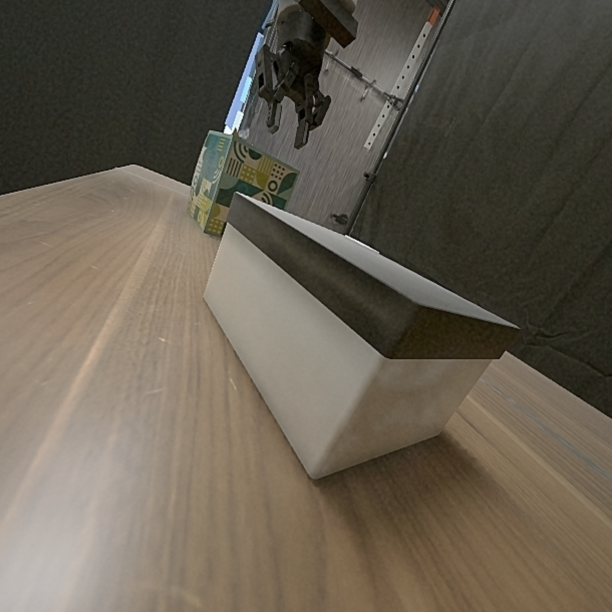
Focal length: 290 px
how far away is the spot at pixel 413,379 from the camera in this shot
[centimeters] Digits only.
11.9

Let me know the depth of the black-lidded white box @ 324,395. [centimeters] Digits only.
11.6

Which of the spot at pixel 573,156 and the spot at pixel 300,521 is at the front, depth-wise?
spot at pixel 300,521

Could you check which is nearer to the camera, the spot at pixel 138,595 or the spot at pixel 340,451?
spot at pixel 138,595

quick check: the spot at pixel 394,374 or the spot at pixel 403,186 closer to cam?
spot at pixel 394,374

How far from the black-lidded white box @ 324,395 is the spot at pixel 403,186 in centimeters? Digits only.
99.4

